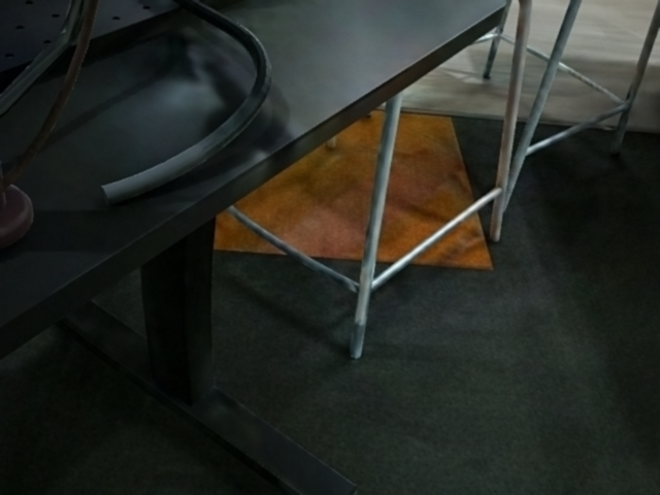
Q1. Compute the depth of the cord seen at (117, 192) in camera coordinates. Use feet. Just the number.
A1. 1.0

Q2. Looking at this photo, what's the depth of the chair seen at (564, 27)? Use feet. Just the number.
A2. 4.6

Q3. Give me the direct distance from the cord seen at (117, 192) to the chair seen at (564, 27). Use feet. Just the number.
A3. 4.2

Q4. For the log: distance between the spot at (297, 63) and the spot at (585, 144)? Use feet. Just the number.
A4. 5.3

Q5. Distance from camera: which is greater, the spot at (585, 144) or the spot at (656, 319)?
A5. spot at (585, 144)

